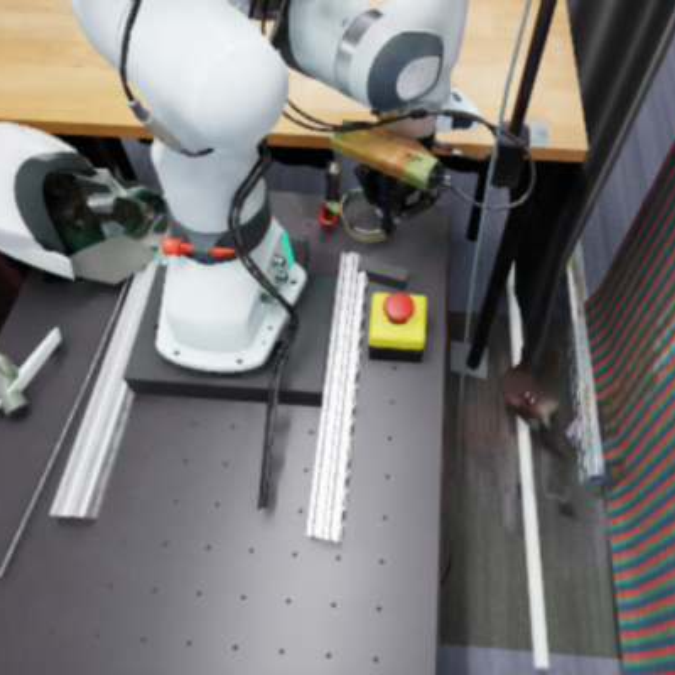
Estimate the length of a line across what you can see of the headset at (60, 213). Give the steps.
True span: about 16.6 cm
Edges: (34, 266), (87, 160)
Apparent span = sqrt((87 - 34)^2 + (266 - 160)^2) = 119 px
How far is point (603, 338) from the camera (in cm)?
158.2
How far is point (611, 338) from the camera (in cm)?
152.8
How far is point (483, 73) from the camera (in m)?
1.135
